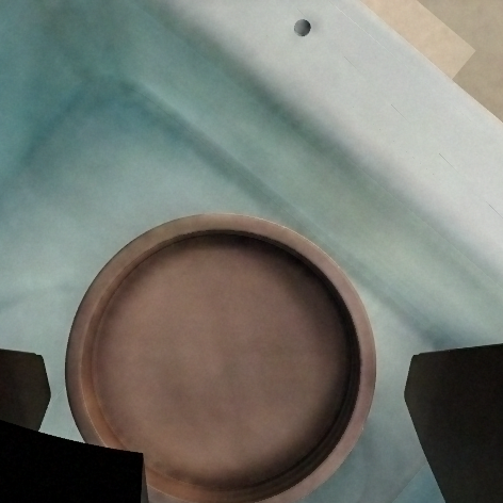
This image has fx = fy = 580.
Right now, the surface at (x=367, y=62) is 3 inches from the gripper tips.
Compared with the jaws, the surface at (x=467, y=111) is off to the right.
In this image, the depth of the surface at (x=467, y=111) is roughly 5 inches.
